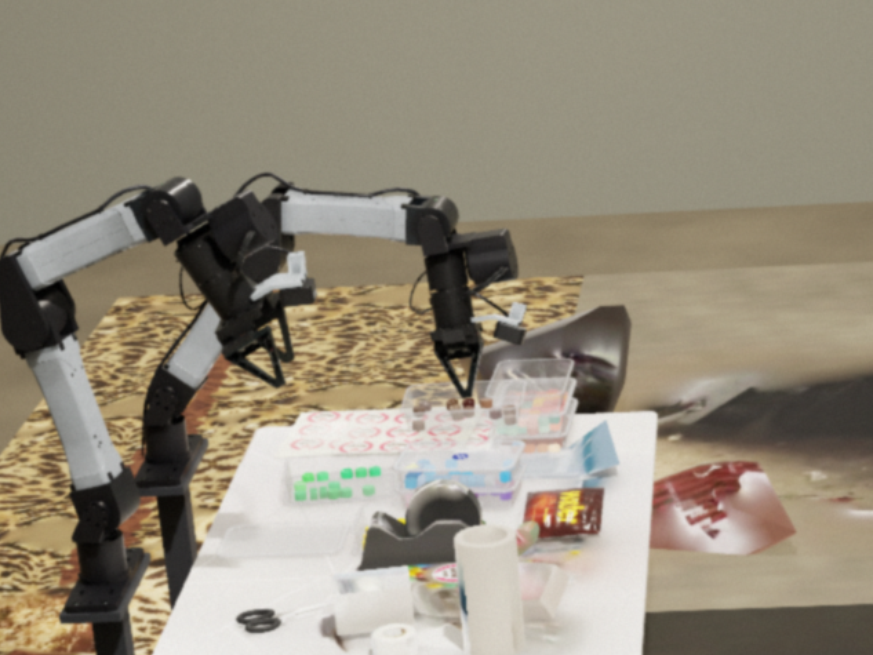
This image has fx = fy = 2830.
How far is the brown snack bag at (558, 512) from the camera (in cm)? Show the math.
True size ~ 10.9 cm
Edge pixels: (524, 515), (602, 509)
Apparent size = sqrt((602 - 524)**2 + (515 - 509)**2) = 78 px
Depth = focal length * true size / apparent size = 2830 * 10.9 / 78 = 395.5 cm
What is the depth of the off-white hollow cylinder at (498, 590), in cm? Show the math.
True size ~ 7.6 cm
Edge pixels: (459, 594), (521, 589)
Apparent size = sqrt((521 - 459)**2 + (594 - 589)**2) = 62 px
Depth = focal length * true size / apparent size = 2830 * 7.6 / 62 = 346.9 cm
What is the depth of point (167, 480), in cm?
409.9
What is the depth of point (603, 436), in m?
4.094
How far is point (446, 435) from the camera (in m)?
4.260
